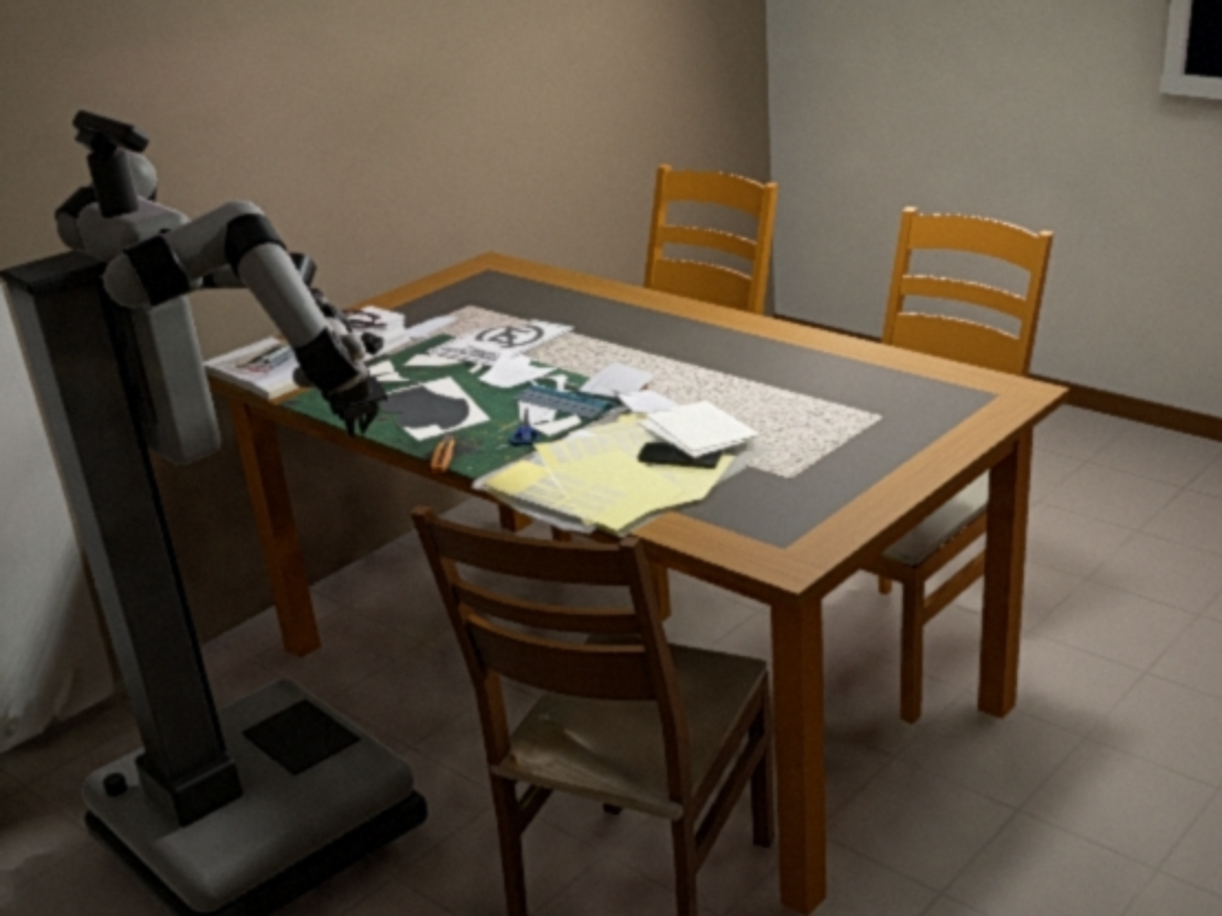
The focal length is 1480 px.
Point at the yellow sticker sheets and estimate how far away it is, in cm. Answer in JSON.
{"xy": [580, 445], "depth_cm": 270.5}
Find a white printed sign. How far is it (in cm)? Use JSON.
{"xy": [531, 335], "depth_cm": 321.8}
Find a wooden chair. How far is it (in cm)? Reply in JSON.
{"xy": [652, 749], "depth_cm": 244.8}
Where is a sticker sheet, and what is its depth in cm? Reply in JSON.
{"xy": [584, 492], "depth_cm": 254.5}
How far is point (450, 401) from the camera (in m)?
2.93
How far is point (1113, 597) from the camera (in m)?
3.54
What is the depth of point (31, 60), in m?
2.87
